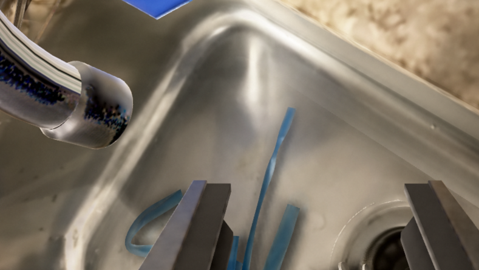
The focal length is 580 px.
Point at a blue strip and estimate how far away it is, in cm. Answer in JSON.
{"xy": [134, 249], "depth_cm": 51.6}
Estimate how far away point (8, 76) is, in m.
0.115
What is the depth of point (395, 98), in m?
0.424
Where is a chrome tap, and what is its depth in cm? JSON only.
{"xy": [62, 95], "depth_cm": 12.7}
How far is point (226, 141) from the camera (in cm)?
50.5
